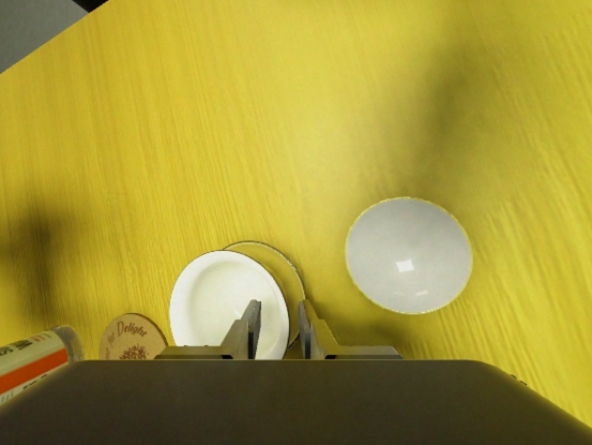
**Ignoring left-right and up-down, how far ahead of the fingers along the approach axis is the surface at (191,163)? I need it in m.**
0.072 m in the pointing direction.

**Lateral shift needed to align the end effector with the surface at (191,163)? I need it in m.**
That's 0.090 m to the left.

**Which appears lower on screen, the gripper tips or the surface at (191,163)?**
In the frame, the gripper tips appear lower than the surface at (191,163).

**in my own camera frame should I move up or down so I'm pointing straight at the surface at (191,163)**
Camera frame says up.

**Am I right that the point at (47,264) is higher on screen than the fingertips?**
Yes.

